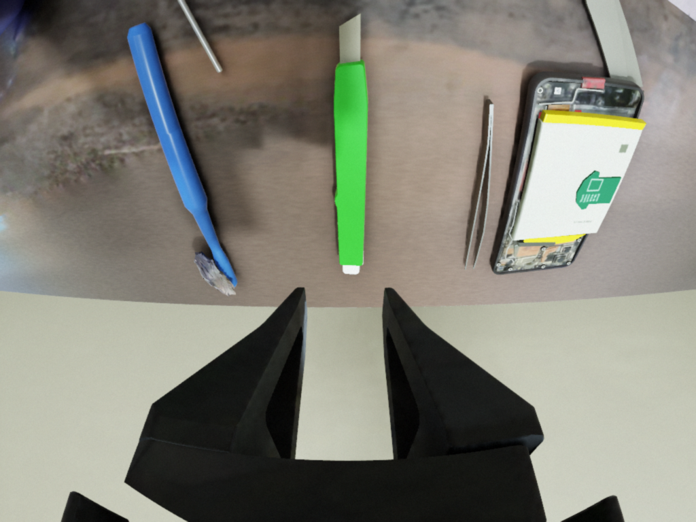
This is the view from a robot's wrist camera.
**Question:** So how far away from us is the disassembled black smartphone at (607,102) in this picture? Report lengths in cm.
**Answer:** 12.7cm

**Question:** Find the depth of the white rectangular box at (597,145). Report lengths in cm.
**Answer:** 14.3cm

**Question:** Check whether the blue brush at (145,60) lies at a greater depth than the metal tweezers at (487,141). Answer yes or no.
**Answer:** No

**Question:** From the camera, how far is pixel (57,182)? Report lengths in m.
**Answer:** 0.178m

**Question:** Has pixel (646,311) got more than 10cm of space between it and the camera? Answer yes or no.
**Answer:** Yes

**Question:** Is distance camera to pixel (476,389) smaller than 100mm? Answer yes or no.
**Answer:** Yes

